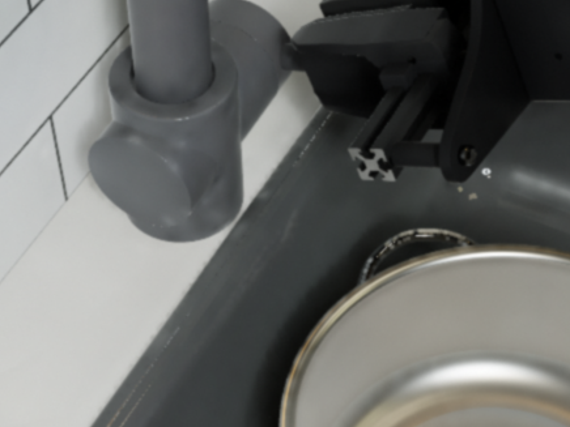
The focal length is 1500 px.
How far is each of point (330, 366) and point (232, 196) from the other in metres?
0.055

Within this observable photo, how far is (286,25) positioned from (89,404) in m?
0.150

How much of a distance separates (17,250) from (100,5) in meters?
0.071

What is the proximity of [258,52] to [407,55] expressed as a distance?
2.23 inches

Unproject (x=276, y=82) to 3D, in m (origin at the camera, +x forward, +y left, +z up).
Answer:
(0.419, 0.002, 0.036)

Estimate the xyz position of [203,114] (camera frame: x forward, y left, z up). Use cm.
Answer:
(38.3, 2.1, 2.5)

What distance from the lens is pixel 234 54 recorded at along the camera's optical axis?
16.05 inches

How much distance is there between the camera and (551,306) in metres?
0.436

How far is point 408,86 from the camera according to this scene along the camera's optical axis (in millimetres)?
369

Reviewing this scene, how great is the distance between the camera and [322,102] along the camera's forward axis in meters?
0.403

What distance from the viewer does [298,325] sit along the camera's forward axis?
43.8cm

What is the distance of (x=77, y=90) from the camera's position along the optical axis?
412 millimetres

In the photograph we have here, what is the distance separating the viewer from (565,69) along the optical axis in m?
0.357

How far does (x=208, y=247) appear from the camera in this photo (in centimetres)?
41.7

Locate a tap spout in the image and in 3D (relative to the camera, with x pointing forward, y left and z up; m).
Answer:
(179, 12), at (0.364, 0.025, 0.049)
